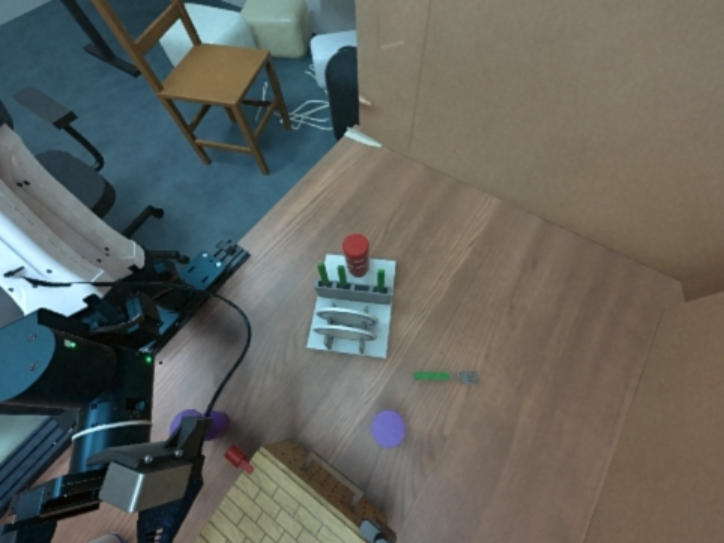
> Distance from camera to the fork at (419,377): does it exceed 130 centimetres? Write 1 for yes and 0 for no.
0
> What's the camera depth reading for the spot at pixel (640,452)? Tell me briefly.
Looks like 42.7 centimetres.
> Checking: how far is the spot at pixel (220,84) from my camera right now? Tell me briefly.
Depth: 140.0 centimetres.
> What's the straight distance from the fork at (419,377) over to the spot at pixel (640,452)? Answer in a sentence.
It's about 32.6 centimetres.
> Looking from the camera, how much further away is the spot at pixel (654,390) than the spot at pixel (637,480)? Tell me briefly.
Something like 6.4 centimetres.
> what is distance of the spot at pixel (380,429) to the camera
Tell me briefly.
Somewhere near 41.2 centimetres.
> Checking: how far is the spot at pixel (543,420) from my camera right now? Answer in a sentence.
The camera is 48.8 centimetres from the spot at pixel (543,420).
